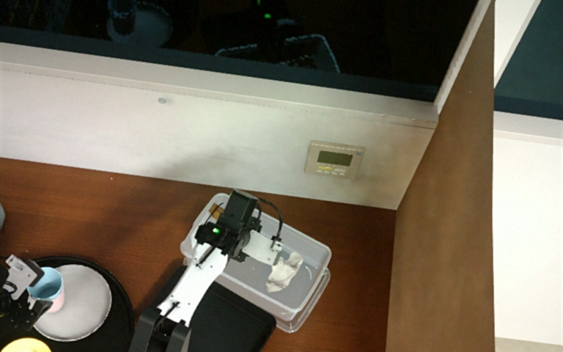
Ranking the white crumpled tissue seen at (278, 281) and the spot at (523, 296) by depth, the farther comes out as the spot at (523, 296).
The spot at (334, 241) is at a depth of 1.98m.
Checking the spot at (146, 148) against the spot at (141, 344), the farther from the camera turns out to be the spot at (146, 148).
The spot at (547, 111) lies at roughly 1.74m from the camera.
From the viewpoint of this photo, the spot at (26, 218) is 1.93m away.
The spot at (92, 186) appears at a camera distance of 1.99m.
